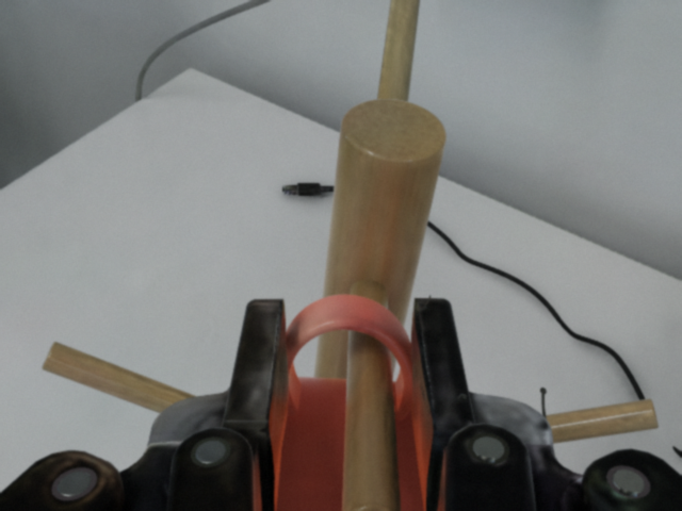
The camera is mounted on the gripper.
depth of the black cable at (584, 340)
Approximately 588mm.
distance from the black cable at (584, 340) to the spot at pixel (259, 365)?
Approximately 499mm.
Give me the direct distance from the spot at pixel (106, 376) to the spot at pixel (27, 298).
Approximately 378mm.
Estimate the distance between the camera and the spot at pixel (217, 360).
Approximately 550mm.
how far apart the spot at pixel (590, 451) and the spot at pixel (143, 432)
Approximately 295mm.
